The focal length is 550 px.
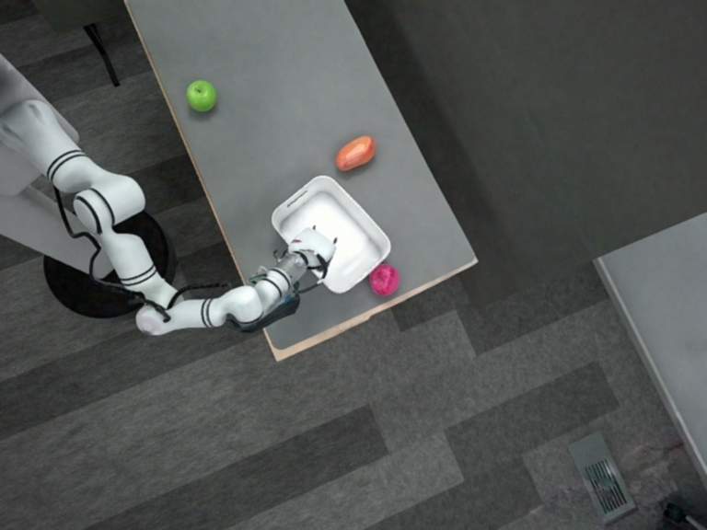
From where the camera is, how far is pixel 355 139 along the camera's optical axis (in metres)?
1.517

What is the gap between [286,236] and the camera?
149.0 centimetres

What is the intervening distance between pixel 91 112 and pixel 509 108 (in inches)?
71.20

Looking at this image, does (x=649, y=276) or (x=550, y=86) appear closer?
(x=550, y=86)

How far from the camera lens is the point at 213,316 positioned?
110.8cm

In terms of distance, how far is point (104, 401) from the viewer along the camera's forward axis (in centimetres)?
211.4

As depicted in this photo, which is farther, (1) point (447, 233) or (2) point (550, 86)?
(1) point (447, 233)

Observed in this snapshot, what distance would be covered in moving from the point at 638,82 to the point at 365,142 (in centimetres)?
71.3

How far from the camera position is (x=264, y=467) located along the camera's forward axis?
2.107 meters

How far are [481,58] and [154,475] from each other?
1.842 metres

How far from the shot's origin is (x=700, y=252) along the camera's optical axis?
1780mm

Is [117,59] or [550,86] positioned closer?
[550,86]

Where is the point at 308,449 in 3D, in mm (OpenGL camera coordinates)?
(-174, -719, -2132)

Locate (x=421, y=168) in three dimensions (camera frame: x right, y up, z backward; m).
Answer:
(0.193, 0.274, -1.559)

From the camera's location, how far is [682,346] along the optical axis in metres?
2.037

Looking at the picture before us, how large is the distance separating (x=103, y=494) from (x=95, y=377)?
434mm

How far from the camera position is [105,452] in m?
2.078
